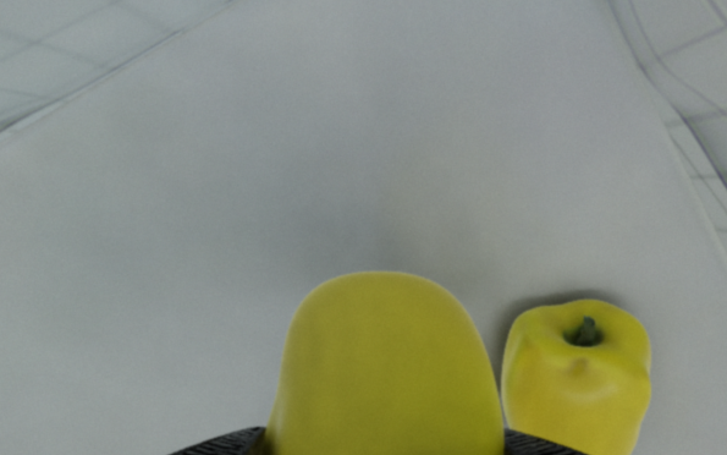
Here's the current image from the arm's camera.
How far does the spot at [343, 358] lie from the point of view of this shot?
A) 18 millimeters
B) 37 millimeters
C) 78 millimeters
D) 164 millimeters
D
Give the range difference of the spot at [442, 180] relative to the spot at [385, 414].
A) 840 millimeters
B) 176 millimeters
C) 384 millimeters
B
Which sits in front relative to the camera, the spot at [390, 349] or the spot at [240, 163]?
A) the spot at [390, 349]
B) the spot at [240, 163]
A
